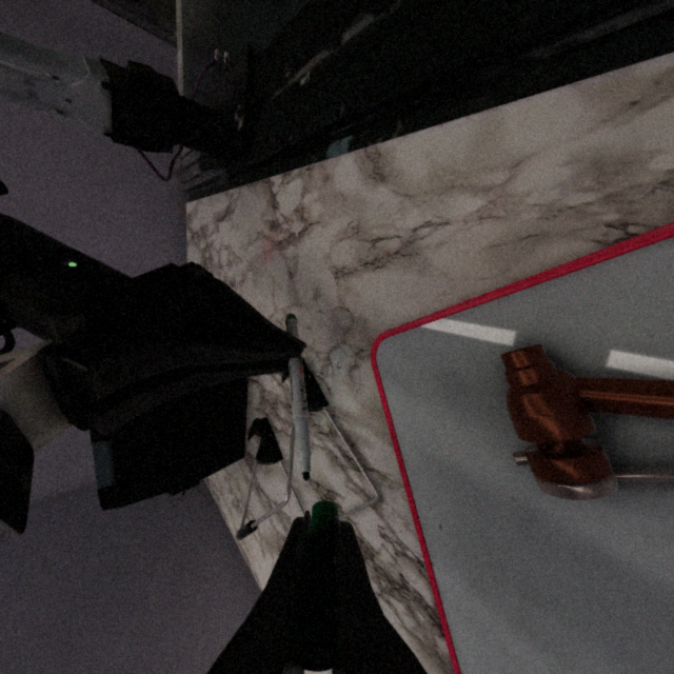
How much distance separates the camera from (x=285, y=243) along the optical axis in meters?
0.352

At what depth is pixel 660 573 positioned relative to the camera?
13.0 centimetres

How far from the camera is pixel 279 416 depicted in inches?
15.88

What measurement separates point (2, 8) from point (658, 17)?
0.880 metres

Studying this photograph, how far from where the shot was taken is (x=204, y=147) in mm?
421

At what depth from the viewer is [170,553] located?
1.877 feet

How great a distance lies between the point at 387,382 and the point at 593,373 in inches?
5.36

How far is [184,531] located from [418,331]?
0.731 meters

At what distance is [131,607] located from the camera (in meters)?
0.480

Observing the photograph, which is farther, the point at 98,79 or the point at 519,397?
the point at 98,79

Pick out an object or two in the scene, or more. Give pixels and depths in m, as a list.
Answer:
- copper-colored hardware (537,404): 0.133 m
- wire stand (268,456): 0.394 m

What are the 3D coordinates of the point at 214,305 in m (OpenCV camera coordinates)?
(-0.091, -0.023, 0.201)

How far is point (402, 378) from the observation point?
0.754 feet

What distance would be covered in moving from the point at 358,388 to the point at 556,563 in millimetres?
178

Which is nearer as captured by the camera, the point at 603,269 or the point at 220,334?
the point at 603,269

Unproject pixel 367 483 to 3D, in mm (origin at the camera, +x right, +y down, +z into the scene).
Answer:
(31, 151, 279)

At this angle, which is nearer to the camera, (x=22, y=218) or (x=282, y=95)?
(x=282, y=95)

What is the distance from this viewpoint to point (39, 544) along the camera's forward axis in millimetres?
561
